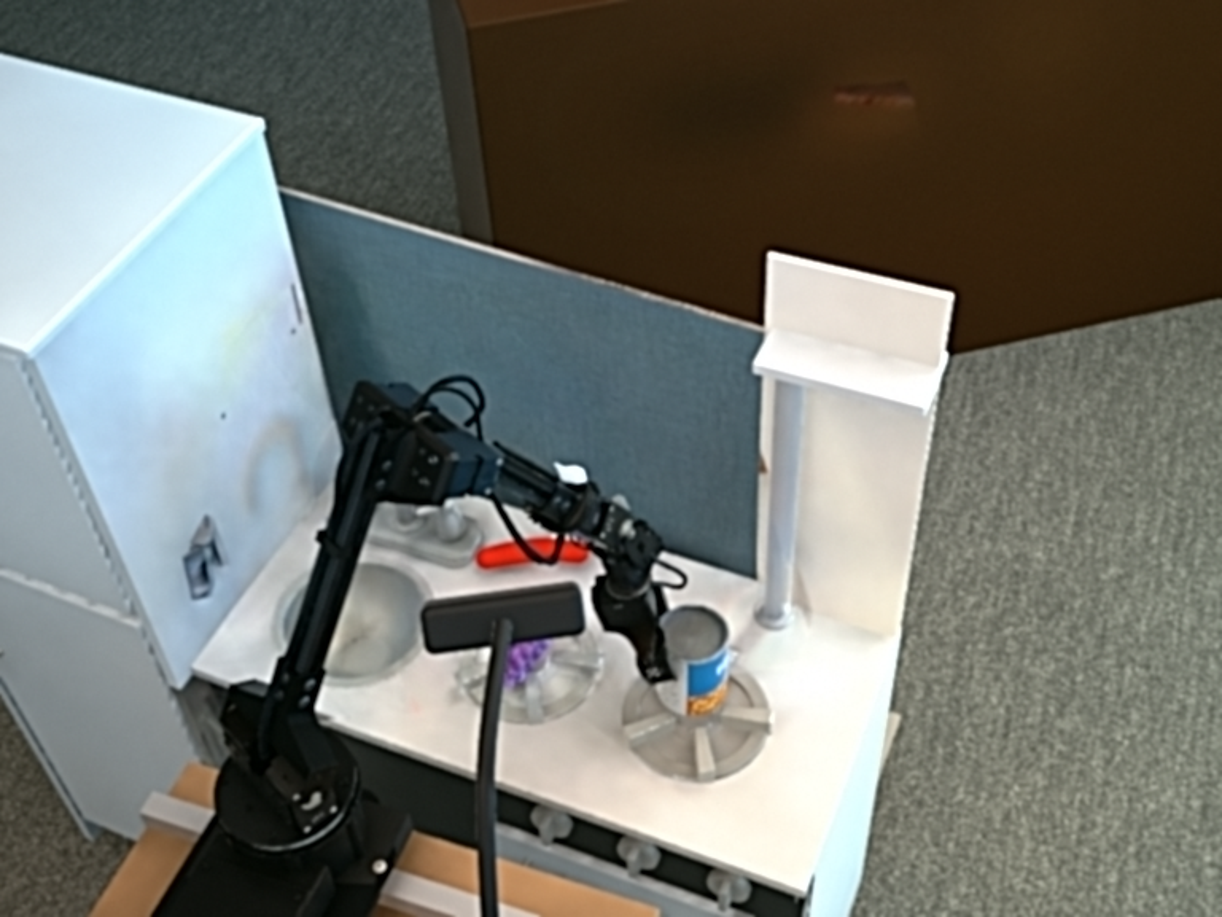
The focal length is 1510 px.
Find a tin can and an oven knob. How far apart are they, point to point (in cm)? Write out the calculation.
Tin can: at (692, 624), depth ≈ 130.3 cm
Oven knob: at (739, 885), depth ≈ 130.0 cm
Gap across the image ≈ 22.7 cm
Depth gap = 130.3 − 130.0 = 0.3 cm
Straight-line distance = √(gap across the image² + depth gap²) = √(22.7² + 0.3²) = 22.7 cm
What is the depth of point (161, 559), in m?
1.34
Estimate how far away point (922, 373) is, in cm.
115.7
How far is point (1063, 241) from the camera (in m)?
2.27
